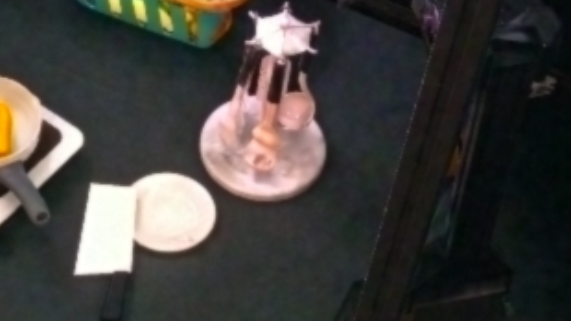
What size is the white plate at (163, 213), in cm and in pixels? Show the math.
Physical size ~ 8.5 cm
Edge pixels: (134, 213), (215, 213)
Size in pixels = 215 - 134 = 81 px
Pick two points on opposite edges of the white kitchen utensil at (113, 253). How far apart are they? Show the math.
Physical size ~ 5.6 cm
Edge pixels: (79, 247), (132, 257)
Size in pixels = sqrt((132 - 79)**2 + (257 - 247)**2) = 54 px
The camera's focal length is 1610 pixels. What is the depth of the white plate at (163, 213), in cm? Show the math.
Distance from the camera = focal length * physical size / size in pixels = 1610 * 8.5 / 81 = 169.0 cm
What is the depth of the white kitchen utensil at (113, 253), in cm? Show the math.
Distance from the camera = focal length * physical size / size in pixels = 1610 * 5.6 / 54 = 167.0 cm
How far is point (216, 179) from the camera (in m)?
1.74
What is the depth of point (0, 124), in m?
1.66
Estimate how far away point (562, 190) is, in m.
1.79
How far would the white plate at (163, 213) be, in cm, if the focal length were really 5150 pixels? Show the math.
Distance from the camera = focal length * physical size / size in pixels = 5150 * 8.5 / 81 = 540.4 cm
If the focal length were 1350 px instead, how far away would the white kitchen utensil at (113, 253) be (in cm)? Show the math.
Distance from the camera = focal length * physical size / size in pixels = 1350 * 5.6 / 54 = 140.0 cm
